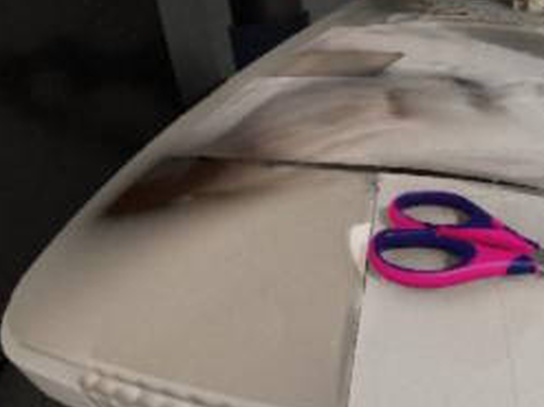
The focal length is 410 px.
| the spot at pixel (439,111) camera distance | 10.1 inches |
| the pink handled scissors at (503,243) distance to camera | 5.3 inches |
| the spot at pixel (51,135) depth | 59.2 inches |
